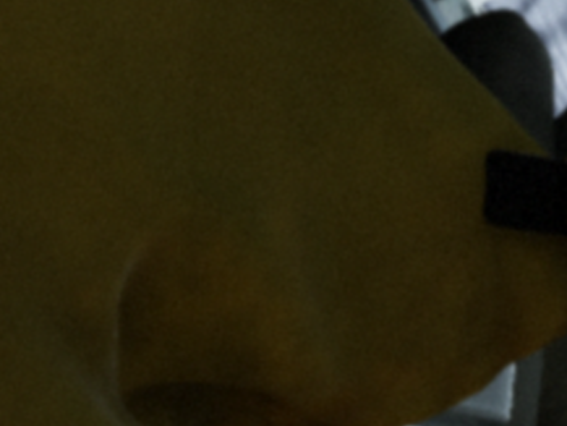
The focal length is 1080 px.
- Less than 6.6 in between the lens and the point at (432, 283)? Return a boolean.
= False
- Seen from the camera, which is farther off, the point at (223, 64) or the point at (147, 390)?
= point at (147, 390)
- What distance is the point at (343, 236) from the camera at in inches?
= 10.7
